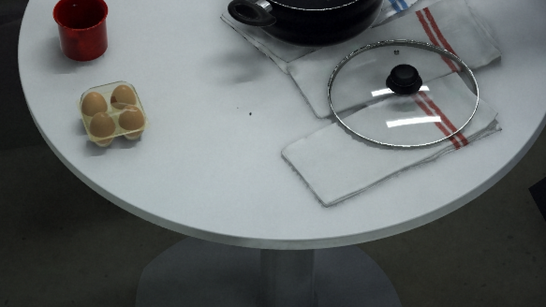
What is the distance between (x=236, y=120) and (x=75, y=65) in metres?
0.30

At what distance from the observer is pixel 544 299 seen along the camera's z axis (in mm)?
4394

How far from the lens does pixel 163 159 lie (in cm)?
369.8

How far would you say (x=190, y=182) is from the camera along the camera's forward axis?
3.66 meters

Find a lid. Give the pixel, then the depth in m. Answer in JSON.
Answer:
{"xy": [374, 104], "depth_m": 3.729}

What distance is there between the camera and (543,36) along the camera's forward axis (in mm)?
3881

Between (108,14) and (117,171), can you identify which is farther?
(108,14)

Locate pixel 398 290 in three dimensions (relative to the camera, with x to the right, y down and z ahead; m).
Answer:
(0.238, 0.260, 4.416)

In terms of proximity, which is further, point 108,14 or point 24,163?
point 24,163

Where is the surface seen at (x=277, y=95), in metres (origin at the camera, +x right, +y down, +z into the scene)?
(0.008, -0.094, 3.793)

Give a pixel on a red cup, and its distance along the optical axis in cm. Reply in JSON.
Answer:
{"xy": [83, 40], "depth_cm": 381.3}

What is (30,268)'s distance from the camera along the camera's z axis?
4.47 m

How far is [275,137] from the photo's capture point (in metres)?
3.73

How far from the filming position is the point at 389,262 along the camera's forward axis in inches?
175.73

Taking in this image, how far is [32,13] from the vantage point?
3935mm

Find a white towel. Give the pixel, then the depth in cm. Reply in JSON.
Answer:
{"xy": [357, 169], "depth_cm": 366.7}

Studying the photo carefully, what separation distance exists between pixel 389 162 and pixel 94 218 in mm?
1033

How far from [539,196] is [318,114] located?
946mm

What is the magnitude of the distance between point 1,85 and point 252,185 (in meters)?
1.03
